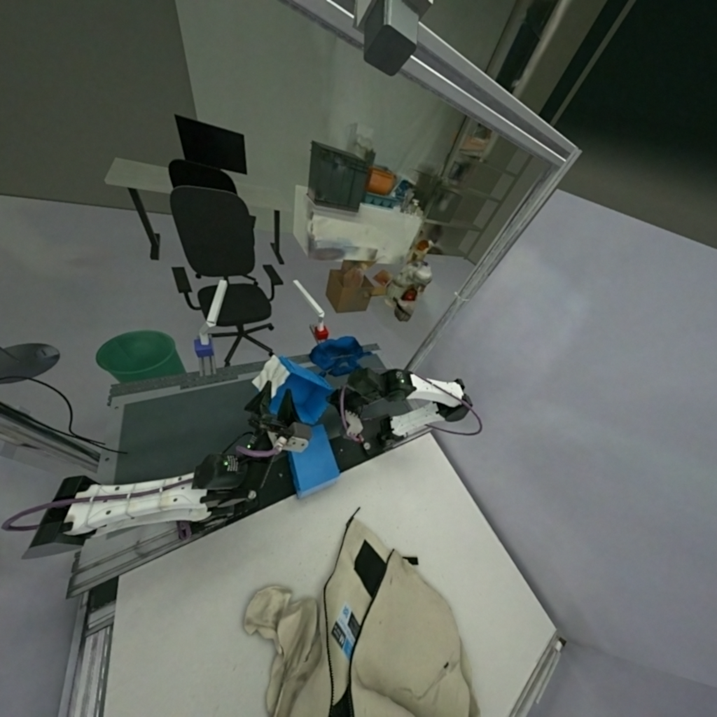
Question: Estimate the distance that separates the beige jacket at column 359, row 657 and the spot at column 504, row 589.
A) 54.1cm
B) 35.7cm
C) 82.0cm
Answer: A

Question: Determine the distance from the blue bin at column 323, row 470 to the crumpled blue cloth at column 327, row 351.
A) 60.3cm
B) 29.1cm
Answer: A

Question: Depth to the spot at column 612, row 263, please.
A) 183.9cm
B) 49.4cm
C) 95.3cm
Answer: B

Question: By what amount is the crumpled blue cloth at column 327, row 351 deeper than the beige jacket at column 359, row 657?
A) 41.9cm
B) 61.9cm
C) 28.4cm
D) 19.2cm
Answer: B

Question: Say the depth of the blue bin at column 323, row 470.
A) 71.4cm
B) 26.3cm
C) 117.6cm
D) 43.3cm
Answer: A

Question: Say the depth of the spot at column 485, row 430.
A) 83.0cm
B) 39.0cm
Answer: A

